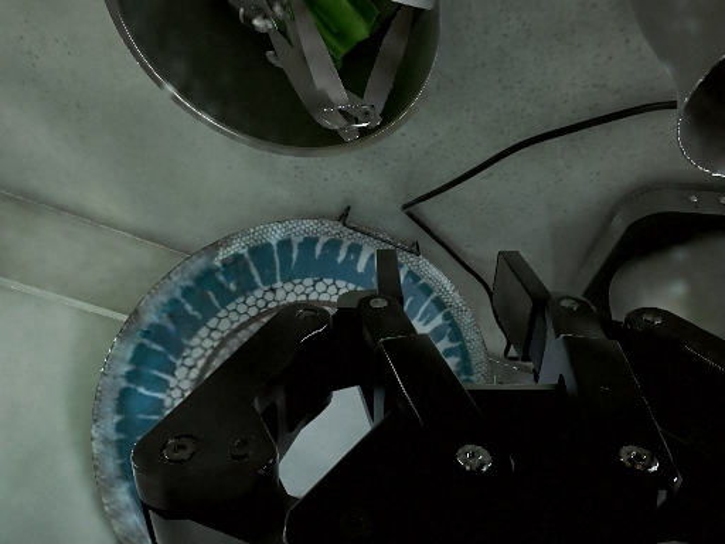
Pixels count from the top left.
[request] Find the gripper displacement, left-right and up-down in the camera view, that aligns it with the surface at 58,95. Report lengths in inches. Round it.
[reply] left by 12, then up by 1
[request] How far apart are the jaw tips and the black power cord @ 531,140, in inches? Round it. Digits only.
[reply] 9
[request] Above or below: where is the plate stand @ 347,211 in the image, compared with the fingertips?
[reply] above
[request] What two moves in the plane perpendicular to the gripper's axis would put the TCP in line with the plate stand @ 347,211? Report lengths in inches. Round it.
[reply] left by 2, then down by 3
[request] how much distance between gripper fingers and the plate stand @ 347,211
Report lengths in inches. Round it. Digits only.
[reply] 13
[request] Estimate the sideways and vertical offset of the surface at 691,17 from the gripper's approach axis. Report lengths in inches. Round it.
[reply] right by 4, then up by 3
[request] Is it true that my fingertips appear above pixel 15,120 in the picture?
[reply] no
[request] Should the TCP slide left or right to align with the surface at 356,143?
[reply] left
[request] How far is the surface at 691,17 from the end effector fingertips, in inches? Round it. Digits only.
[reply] 6
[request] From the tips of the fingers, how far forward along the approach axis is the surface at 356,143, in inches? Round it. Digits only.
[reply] 6
